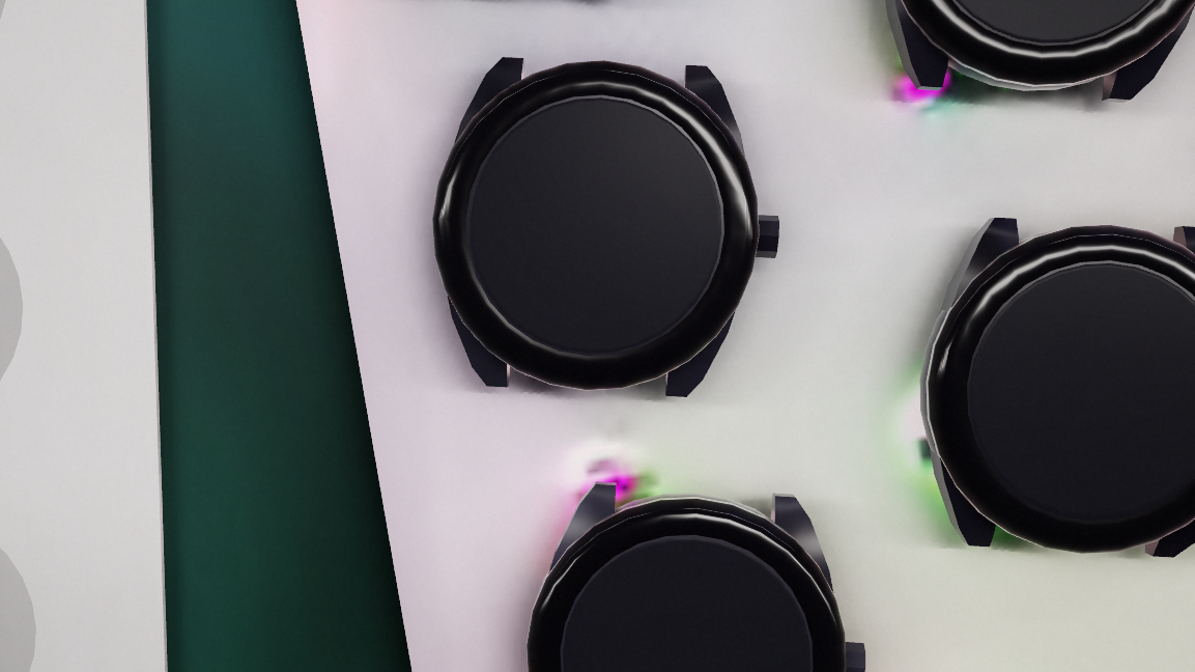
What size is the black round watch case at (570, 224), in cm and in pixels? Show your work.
Physical size ≈ 4.2 cm
Opposite edges: (432, 217), (779, 235)
Size in the image = √((779 − 432)² + (235 − 217)²) = 347 px
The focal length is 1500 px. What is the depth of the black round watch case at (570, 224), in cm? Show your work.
Depth = focal length × physical size / size in the image = 1500 × 4.2 / 347 = 18.2 cm
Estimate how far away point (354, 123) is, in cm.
19.5
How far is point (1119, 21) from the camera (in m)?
0.176
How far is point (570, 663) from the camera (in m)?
0.187
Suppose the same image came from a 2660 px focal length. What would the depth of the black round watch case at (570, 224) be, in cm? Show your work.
Depth = focal length × physical size / size in the image = 2660 × 4.2 / 347 = 32.2 cm
